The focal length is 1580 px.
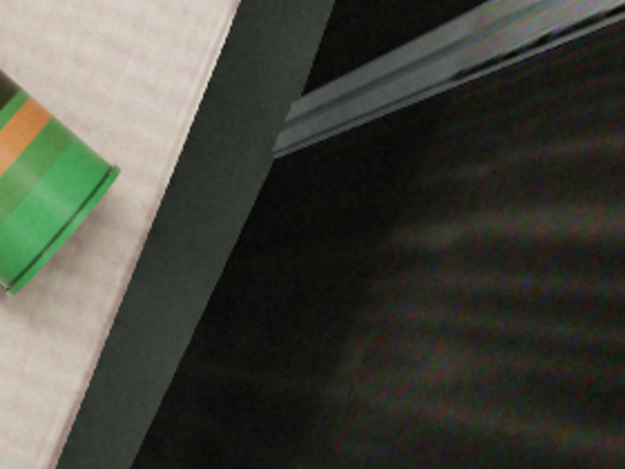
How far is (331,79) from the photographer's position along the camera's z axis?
1333 mm

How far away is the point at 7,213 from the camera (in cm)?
57.7

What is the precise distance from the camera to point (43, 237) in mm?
579

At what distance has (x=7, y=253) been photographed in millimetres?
583
